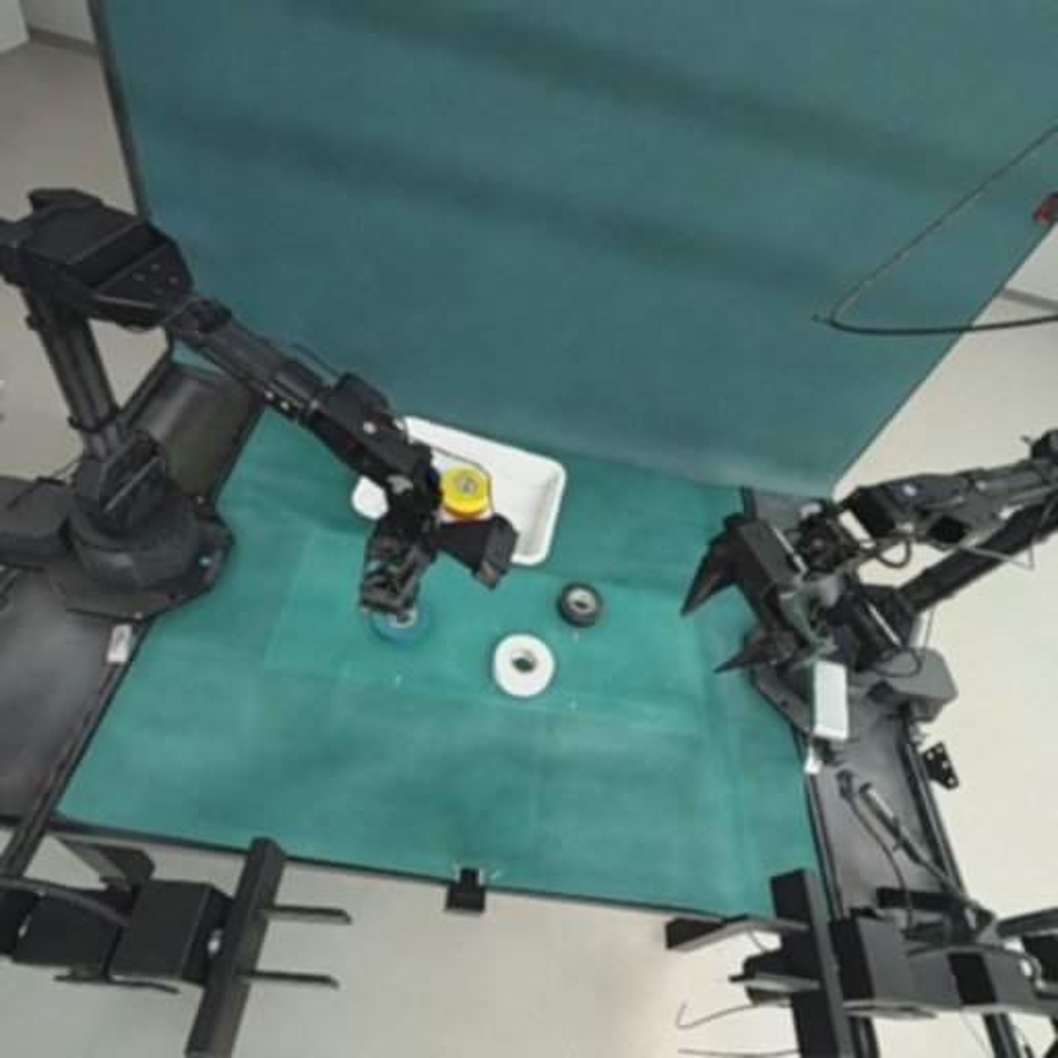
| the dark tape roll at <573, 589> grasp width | 6.4 cm |
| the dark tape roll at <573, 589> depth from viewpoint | 92.2 cm |
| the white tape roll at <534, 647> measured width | 8.1 cm |
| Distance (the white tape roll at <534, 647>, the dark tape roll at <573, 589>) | 11.7 cm |
